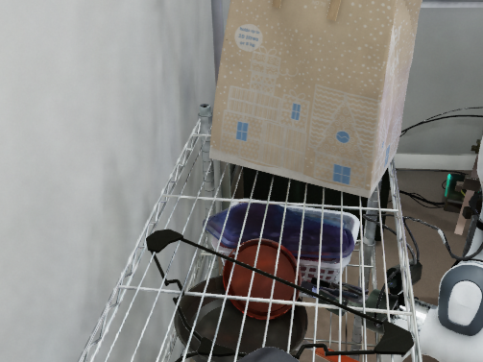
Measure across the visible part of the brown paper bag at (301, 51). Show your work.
Real span ≈ 31.5 cm
Edge pixels: (223, 38), (409, 69)
Span in pixels = sqrt((409 - 223)^2 + (69 - 38)^2) = 189 px
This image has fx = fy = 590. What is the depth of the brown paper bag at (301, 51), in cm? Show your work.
Depth = focal length * real span / span in pixels = 590 * 31.5 / 189 = 98.3 cm
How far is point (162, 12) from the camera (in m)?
1.48
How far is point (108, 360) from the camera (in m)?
1.15
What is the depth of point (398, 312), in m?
0.75
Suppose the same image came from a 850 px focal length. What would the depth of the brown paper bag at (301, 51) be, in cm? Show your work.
Depth = focal length * real span / span in pixels = 850 * 31.5 / 189 = 141.7 cm
